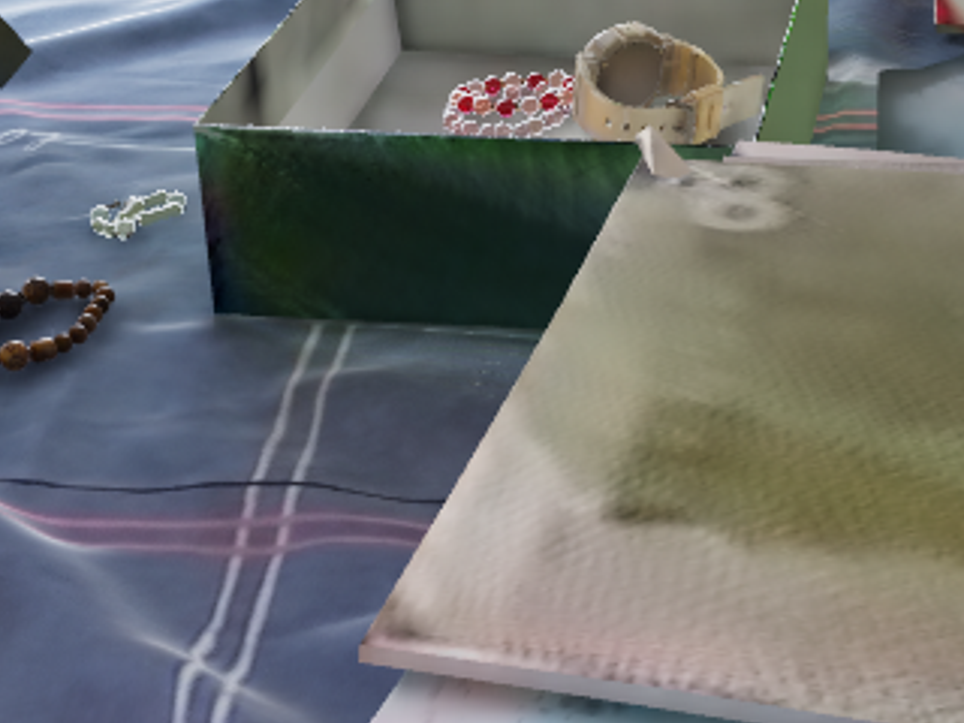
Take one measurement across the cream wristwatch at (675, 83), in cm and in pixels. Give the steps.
Physical size ≈ 8.1 cm
Edges: (575, 79), (762, 87)
Size in the image = √((762 - 575)² + (87 - 79)²) = 187 px
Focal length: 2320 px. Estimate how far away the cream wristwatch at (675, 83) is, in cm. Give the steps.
Distance = focal length × physical size / size in the image = 2320 × 8.1 / 187 = 100.5 cm
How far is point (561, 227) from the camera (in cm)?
81.7
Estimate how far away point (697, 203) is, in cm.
63.6
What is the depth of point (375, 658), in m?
0.464
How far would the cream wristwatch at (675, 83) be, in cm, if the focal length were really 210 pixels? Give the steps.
Distance = focal length × physical size / size in the image = 210 × 8.1 / 187 = 9.1 cm
